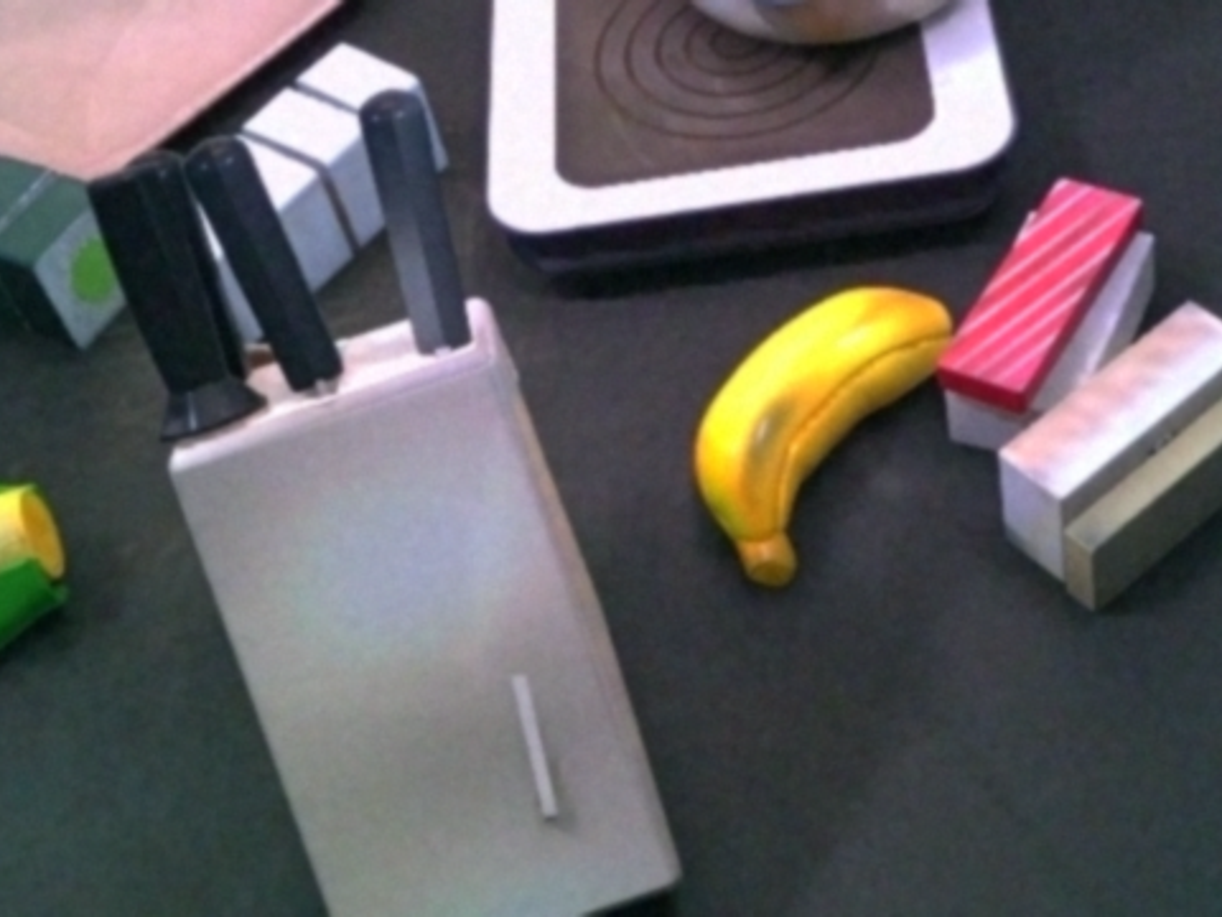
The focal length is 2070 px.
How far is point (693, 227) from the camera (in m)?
0.593
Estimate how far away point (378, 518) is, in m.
0.419
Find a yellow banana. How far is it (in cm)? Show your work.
Position in the image: (754, 459)
Endpoints: (725, 529), (891, 288)
Apparent size = √((891 − 725)² + (529 − 288)²) = 293 px
Real size ≈ 8.1 cm
Depth = focal length × real size ÷ apparent size = 2070 × 8.1 ÷ 293 = 57.2 cm
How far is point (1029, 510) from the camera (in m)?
0.513
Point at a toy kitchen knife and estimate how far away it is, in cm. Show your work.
Position in the image: (301, 342)
Endpoints: (239, 283), (294, 255)
Apparent size = √((294 − 239)² + (283 − 255)²) = 62 px
Real size ≈ 1.2 cm
Depth = focal length × real size ÷ apparent size = 2070 × 1.2 ÷ 62 = 40.1 cm
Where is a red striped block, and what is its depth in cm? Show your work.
Position in the image: (1062, 268)
Endpoints: (1000, 267), (1081, 321)
Apparent size = √((1081 − 1000)² + (321 − 267)²) = 97 px
Real size ≈ 2.6 cm
Depth = focal length × real size ÷ apparent size = 2070 × 2.6 ÷ 97 = 55.5 cm
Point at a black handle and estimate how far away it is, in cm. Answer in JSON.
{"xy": [131, 222], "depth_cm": 40.6}
